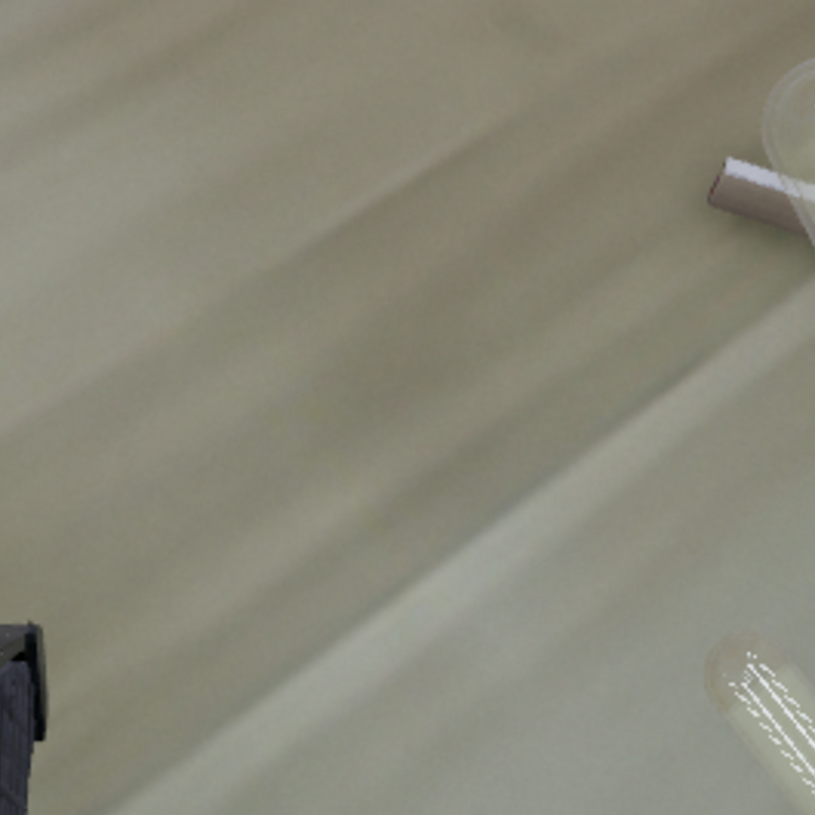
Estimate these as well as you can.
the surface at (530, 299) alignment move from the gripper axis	right by 24 mm, then down by 71 mm
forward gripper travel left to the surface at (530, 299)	227 mm
